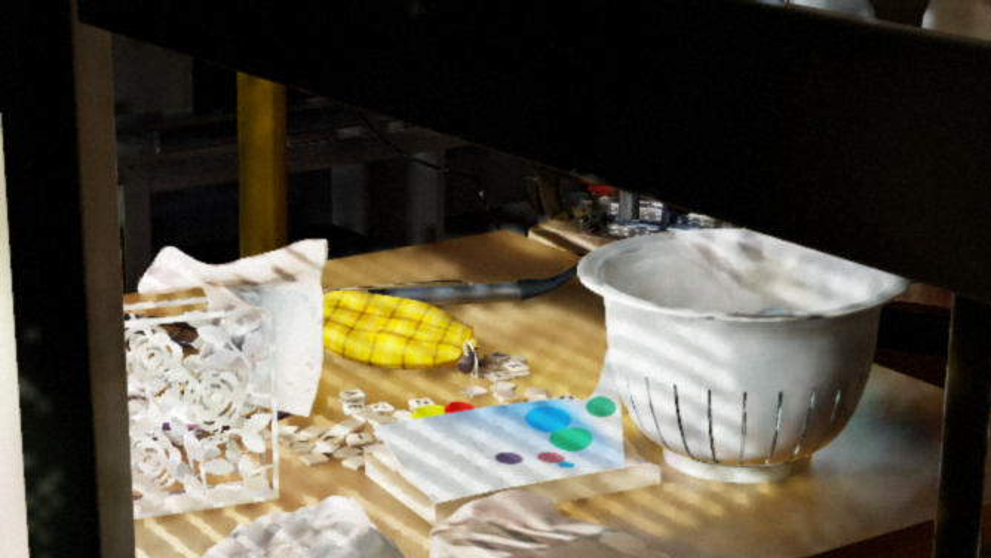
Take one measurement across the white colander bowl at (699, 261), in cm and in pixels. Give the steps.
Actual span ≈ 21.2 cm
Edges: (605, 316), (861, 396)
Apparent span = sqrt((861 - 605)^2 + (396 - 316)^2) = 268 px
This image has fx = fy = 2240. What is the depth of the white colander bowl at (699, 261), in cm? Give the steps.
Depth = focal length * actual span / apparent span = 2240 * 21.2 / 268 = 177.2 cm
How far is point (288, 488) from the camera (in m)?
1.759
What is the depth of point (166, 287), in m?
1.646
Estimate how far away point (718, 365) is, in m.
1.711
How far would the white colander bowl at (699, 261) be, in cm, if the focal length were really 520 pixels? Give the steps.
Depth = focal length * actual span / apparent span = 520 * 21.2 / 268 = 41.1 cm
